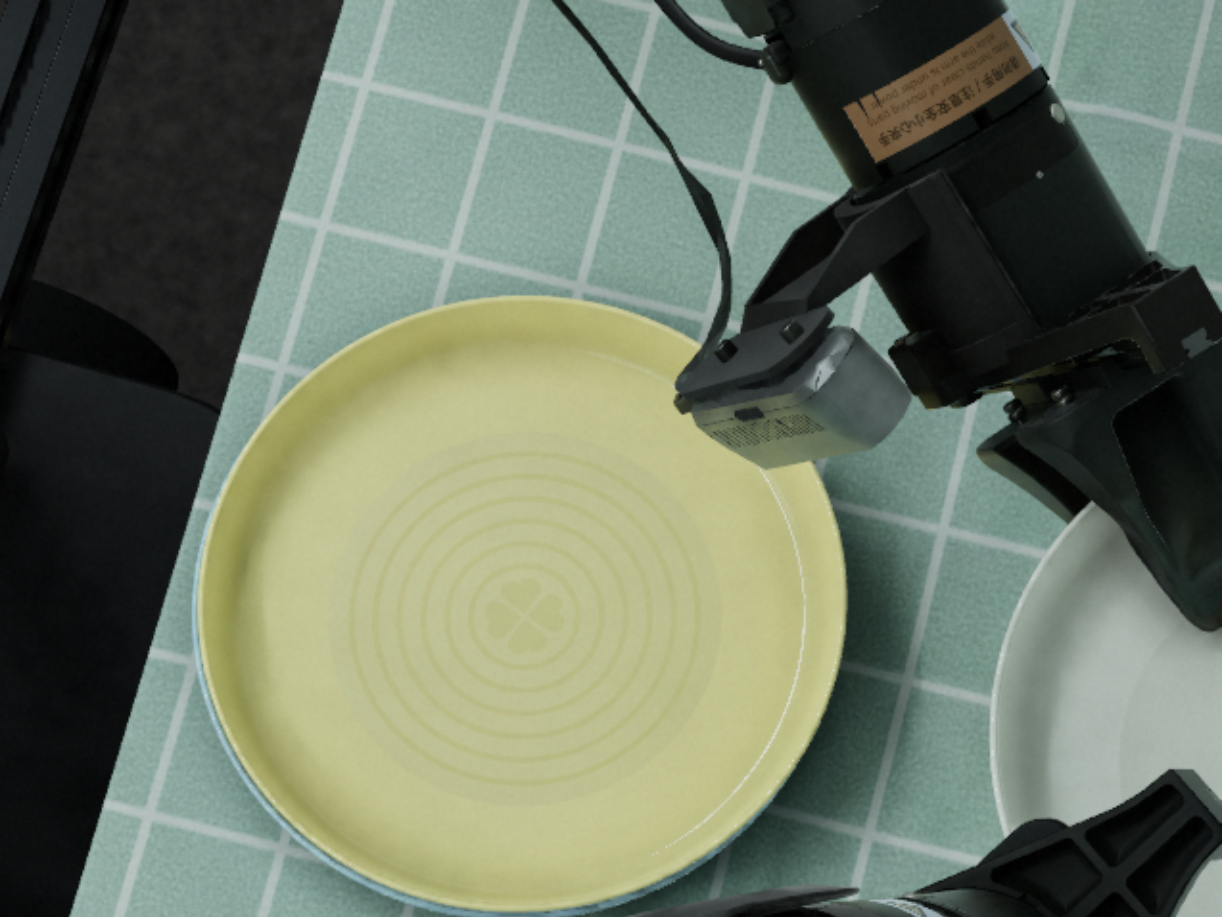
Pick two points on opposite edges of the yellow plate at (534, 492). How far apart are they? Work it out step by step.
True span ≈ 18.2 cm
Edges: (301, 380), (733, 834)
Span in the image = sqrt((733 - 301)^2 + (834 - 380)^2) = 627 px
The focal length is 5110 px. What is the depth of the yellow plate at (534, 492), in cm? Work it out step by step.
Distance from the camera = focal length * true span / span in the image = 5110 * 18.2 / 627 = 148.3 cm
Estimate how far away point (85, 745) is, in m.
2.04
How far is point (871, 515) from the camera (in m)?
1.49
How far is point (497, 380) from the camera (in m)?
1.49
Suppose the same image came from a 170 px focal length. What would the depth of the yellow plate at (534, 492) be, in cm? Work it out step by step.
Distance from the camera = focal length * true span / span in the image = 170 * 18.2 / 627 = 4.9 cm
